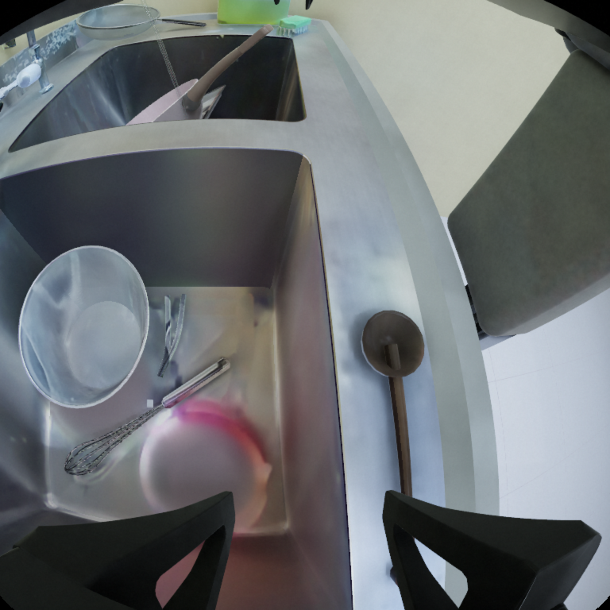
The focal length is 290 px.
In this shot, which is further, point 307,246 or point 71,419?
point 71,419

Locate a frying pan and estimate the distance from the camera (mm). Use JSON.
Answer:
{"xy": [197, 93], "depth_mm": 342}

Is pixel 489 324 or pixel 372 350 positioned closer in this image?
pixel 372 350

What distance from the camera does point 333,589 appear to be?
15.7 cm

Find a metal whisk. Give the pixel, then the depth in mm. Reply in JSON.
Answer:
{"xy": [186, 388], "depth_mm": 409}

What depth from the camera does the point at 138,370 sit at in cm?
42.5

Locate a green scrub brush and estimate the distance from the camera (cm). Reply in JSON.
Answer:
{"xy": [299, 26], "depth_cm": 47.1}

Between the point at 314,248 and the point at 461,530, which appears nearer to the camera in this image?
the point at 461,530

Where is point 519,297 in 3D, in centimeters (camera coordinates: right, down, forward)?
(19.9, -0.7, 21.9)

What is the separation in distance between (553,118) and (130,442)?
66.5 cm

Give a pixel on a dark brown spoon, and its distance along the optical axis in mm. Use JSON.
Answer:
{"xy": [389, 337], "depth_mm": 201}

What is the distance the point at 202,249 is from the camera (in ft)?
1.354

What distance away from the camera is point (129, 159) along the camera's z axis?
249mm

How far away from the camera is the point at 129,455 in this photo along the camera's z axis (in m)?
0.364

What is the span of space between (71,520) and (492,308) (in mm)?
653

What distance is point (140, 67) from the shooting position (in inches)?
18.83

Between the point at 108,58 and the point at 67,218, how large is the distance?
50.6 cm

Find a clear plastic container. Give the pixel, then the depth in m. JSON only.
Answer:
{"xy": [81, 368], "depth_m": 0.395}

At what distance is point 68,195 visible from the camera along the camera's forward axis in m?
0.268

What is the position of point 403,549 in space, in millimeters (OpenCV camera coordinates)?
(32, 80, 67)

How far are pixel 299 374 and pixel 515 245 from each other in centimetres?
25.2

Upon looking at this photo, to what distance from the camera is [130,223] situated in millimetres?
338
